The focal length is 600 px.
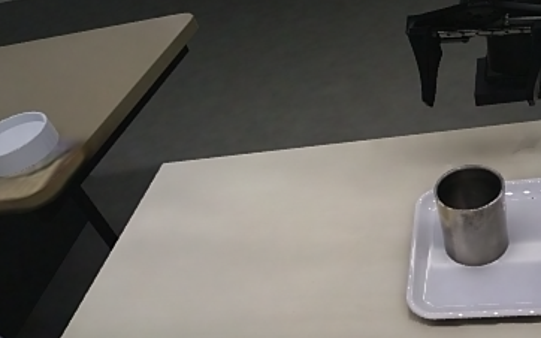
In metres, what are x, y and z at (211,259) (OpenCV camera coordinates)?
(-0.070, 0.111, 0.747)

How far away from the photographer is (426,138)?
797 mm

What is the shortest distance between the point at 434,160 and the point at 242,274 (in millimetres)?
280

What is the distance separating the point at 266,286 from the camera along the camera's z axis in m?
0.679

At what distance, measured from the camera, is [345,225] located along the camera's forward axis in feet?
2.347

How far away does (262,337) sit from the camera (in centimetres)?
62.2

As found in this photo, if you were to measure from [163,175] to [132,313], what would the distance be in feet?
0.863

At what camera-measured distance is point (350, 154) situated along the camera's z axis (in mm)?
823

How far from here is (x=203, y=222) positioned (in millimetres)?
811

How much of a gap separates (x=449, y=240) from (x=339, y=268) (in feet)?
0.431

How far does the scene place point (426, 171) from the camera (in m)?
0.744

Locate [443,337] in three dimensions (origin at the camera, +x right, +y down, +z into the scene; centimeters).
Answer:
(16.4, 16.0, 54.4)

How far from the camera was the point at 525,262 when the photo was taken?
57.6 centimetres

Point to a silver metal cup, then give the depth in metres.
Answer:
[478, 196], 0.619 metres

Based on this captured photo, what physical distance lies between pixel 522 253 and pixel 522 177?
0.126m
